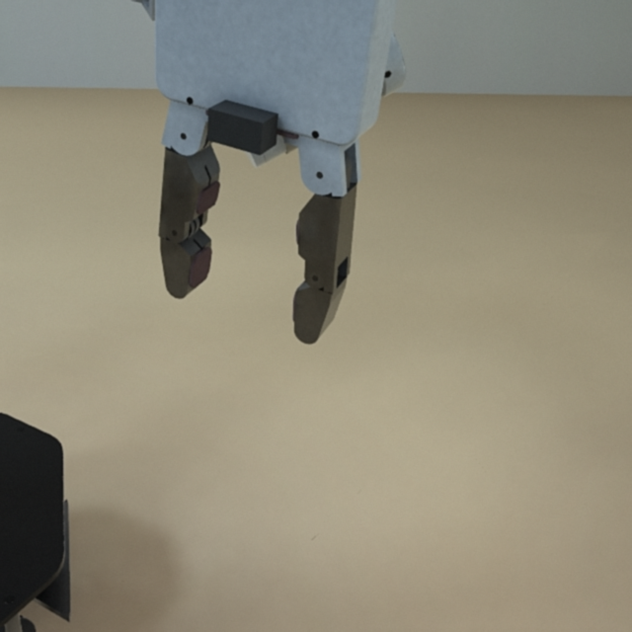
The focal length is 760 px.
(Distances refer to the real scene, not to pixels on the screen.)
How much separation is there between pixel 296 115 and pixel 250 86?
3.7 centimetres

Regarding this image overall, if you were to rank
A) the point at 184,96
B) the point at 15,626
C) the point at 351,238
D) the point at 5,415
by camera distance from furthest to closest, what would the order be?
1. the point at 5,415
2. the point at 15,626
3. the point at 351,238
4. the point at 184,96

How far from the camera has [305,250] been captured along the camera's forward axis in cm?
54.9

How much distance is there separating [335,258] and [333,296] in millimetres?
35

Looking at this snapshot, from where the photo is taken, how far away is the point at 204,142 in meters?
0.548

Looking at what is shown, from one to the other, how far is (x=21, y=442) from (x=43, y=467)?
0.271 feet

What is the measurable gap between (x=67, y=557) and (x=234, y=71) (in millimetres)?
984

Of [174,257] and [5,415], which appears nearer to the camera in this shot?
[174,257]

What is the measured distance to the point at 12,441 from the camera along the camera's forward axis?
1.292m

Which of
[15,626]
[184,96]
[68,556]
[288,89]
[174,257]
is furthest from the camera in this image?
[68,556]

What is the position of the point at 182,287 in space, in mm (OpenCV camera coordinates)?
(-109, -23, 618)

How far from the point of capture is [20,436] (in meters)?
1.306

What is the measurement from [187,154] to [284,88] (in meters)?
0.099

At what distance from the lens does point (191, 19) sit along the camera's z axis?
49.6 cm

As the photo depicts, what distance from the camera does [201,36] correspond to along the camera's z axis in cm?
49.9

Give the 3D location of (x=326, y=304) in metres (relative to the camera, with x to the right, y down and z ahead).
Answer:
(0.008, -0.009, 0.567)

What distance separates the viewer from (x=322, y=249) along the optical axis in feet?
1.782

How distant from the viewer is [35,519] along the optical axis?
44.78 inches

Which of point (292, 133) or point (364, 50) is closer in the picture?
point (364, 50)

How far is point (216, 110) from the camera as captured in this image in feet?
1.625

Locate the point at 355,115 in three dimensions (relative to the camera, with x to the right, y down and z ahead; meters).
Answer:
(0.025, -0.128, 0.482)
